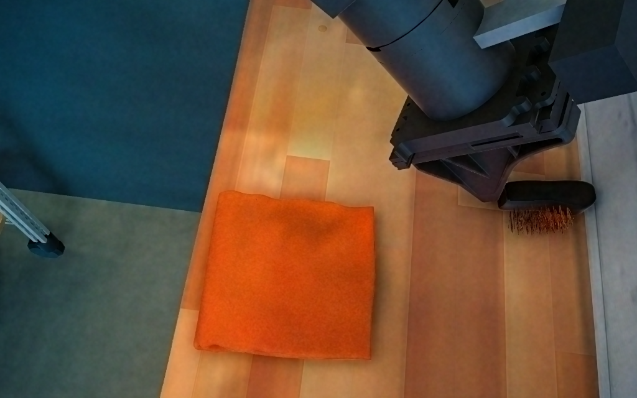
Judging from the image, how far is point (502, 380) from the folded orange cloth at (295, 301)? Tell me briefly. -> Best guess: 13.4 cm.
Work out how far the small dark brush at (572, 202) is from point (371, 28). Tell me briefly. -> About 19.3 cm.
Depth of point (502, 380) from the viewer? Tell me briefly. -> The camera is 34.6 cm from point (502, 380).
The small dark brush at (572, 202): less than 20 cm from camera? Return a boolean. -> false
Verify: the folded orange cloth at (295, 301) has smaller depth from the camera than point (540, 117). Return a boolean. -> false
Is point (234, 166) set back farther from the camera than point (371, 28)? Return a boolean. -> true
